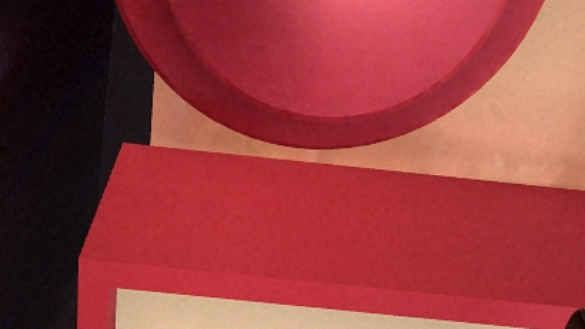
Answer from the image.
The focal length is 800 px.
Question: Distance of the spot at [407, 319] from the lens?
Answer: Around 17.5 cm.

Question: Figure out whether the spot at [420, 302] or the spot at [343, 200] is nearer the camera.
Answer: The spot at [420, 302].

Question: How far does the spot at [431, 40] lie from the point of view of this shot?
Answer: Around 16.0 cm.

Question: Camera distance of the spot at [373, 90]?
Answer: Around 16.4 cm.

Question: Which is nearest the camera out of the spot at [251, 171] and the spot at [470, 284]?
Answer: The spot at [470, 284].

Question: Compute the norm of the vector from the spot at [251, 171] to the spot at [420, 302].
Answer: Around 5.7 cm.

